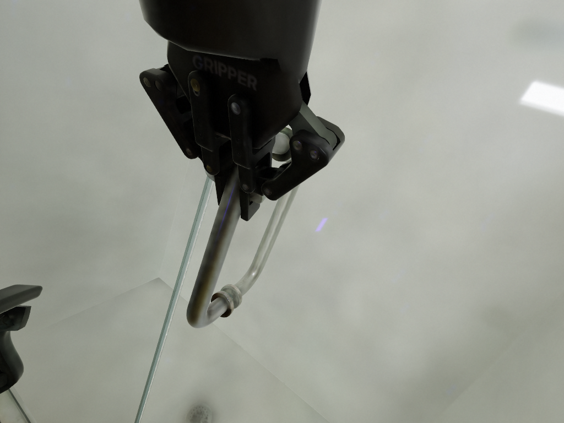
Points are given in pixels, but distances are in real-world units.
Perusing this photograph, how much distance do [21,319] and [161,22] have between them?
61.0cm

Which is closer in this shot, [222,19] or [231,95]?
[222,19]

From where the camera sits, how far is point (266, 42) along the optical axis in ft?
0.277

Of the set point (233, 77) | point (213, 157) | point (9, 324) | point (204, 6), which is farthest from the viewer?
point (9, 324)

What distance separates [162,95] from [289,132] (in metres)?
0.107

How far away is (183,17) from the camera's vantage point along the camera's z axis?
0.250ft

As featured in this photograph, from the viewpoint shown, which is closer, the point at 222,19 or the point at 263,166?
the point at 222,19

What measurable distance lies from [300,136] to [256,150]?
4.0 cm

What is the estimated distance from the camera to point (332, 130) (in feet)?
0.401

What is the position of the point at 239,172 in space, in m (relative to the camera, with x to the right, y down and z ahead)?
(-0.029, -0.026, 0.154)

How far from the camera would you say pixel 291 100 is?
10.7cm

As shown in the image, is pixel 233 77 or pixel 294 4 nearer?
pixel 294 4

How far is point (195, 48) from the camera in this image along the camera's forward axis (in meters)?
0.085

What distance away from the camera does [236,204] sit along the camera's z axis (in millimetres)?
181

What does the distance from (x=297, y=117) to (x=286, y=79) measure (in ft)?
0.063

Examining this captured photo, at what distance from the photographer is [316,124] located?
0.386 ft

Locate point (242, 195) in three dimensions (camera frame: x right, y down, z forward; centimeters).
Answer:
(-3.0, -1.2, 17.3)

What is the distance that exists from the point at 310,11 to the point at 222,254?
0.170 m

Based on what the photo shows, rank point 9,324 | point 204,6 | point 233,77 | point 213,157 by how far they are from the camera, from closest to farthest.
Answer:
1. point 204,6
2. point 233,77
3. point 213,157
4. point 9,324

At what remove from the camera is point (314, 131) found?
116 mm

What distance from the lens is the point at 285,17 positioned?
8.1cm

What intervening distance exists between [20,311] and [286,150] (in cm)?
58.1

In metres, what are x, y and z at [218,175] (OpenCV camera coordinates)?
(-0.049, -0.028, 0.176)
